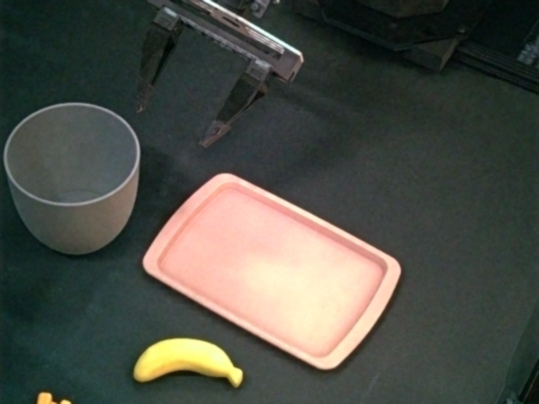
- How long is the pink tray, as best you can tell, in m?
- about 0.23 meters
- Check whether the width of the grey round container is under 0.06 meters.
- no
